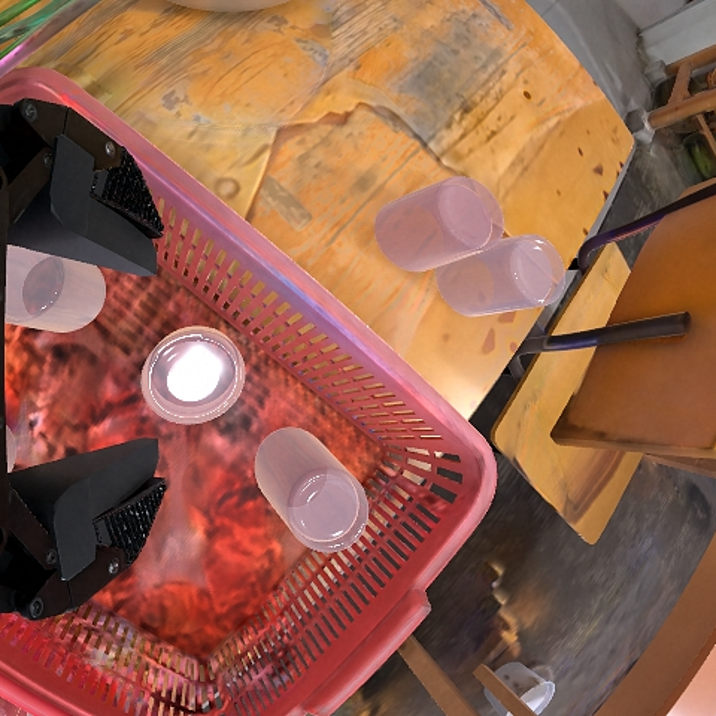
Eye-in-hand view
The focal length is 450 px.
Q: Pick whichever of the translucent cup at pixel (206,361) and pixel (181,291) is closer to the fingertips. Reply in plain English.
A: the translucent cup at pixel (206,361)
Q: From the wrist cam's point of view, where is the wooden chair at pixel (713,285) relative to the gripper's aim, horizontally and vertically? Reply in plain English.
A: The move is 397 millimetres right and 60 millimetres up.
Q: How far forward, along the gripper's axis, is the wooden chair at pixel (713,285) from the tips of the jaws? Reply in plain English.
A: 123 millimetres along the approach axis.
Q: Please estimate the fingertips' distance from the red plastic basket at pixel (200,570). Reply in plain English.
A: roughly 201 millimetres
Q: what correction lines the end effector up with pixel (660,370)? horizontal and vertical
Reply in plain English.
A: 348 millimetres right and 12 millimetres down.
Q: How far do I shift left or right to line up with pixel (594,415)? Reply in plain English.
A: 308 millimetres right to line up with pixel (594,415).
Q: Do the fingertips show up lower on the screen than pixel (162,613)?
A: No.
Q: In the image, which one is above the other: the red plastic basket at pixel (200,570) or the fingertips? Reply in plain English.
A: The fingertips appear above the red plastic basket at pixel (200,570) in the image.
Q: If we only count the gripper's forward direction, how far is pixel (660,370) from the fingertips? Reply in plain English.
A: Roughly 149 millimetres ahead of the tips.
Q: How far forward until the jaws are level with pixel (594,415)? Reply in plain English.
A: Still 200 millimetres.
